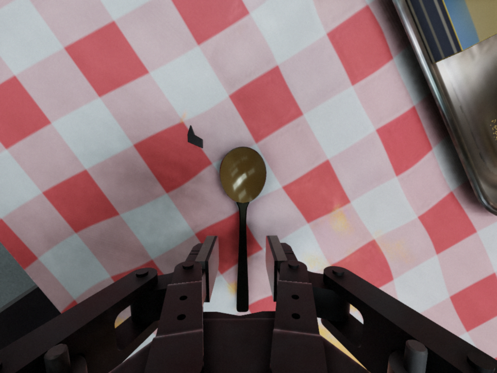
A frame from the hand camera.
- Relative to the gripper's current aim, how far over and up or down is the spoon near (238, 180), in cm? Roughly is fine. Positive means left and down.
= (0, -4)
- Looking down from my wrist, is the surface at (476, 176) off to my left?
= No
- Needed: the hand-frame displacement taking the fingertips to the surface at (395, 89). (in cm) Roughly is fine. Use signs: + is left and down and forward.
= (-12, -11, 5)
- You're looking through the wrist camera. How would you move to aim straight at the surface at (490, 129), in cm? Roughly is fine. Positive means left and down.
= (-19, -8)
- What is the depth gap between the gripper fingertips and the spoon near (238, 180), along the approach direction only, in cm? Roughly is fine.
= 4
- Along the gripper frame's vertical axis, how far is the surface at (476, 176) from where the gripper points, in cm? Roughly is fine. Count down as positive.
= -4
